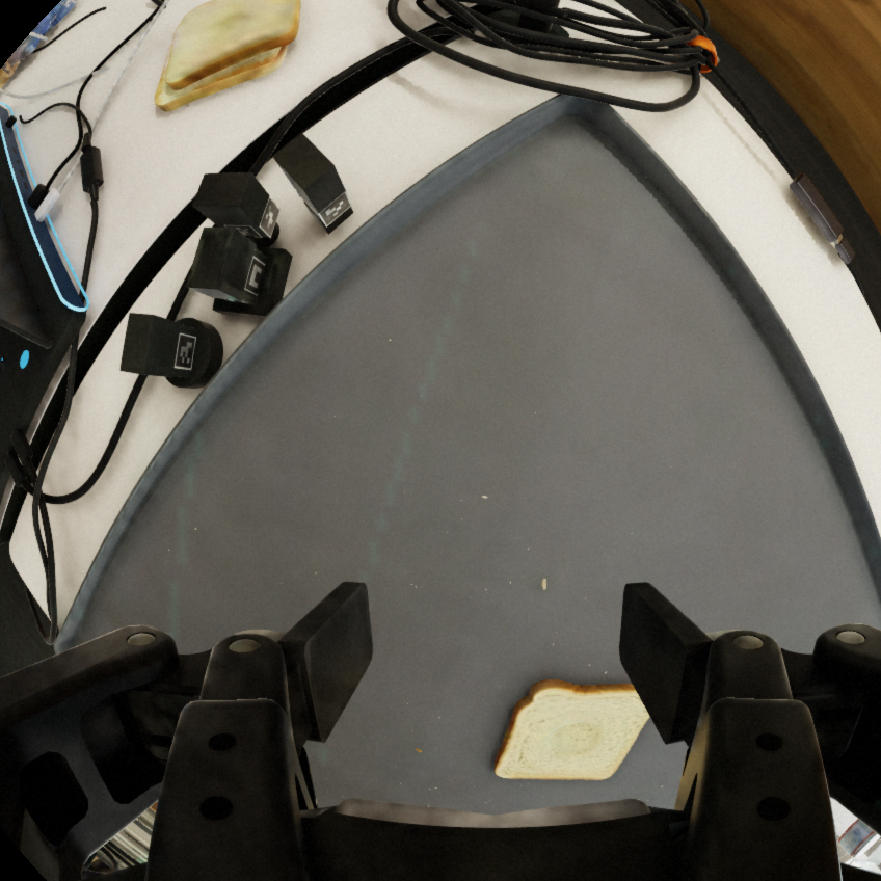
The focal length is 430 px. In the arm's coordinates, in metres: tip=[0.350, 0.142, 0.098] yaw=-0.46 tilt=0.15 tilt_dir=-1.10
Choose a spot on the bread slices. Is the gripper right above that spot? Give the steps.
Bread slices: at (228, 43)
Where the gripper would land: (466, 495)
Error right in the image ≈ -0.179 m
Error up in the image ≈ 0.324 m
Image right, in the arm's axes = (cos(yaw), sin(yaw)) = (cos(-0.46), sin(-0.46)) = (0.896, -0.444)
Image up, in the arm's axes = (-sin(yaw), cos(yaw)) = (0.444, 0.896)
Move = error right × image right + error up × image up = -0.179 × (0.896, -0.444) + 0.324 × (0.444, 0.896) = (-0.017, 0.370) m
New position = tip + move = (0.350, 0.142) + (-0.017, 0.370) = (0.333, 0.512) m
Distance to move = √((-0.017)² + 0.370²) = 0.370 m
Lined up (within 0.02 m)? 0.370 ≥ 0.02, so no
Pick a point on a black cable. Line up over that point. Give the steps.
Black cable: at (69, 391)
Where the gripper would land: (466, 495)
Error right in the image ≈ -0.288 m
Error up in the image ≈ 0.073 m
Image right, in the arm's axes = (cos(yaw), sin(yaw)) = (cos(-0.46), sin(-0.46)) = (0.896, -0.444)
Image up, in the arm's axes = (-sin(yaw), cos(yaw)) = (0.444, 0.896)
Move = error right × image right + error up × image up = -0.288 × (0.896, -0.444) + 0.073 × (0.444, 0.896) = (-0.226, 0.193) m
New position = tip + move = (0.350, 0.142) + (-0.226, 0.193) = (0.124, 0.335) m
Distance to move = √((-0.226)² + 0.193²) = 0.297 m
Lined up before moving (within 0.02 m)? 0.297 ≥ 0.02, so no
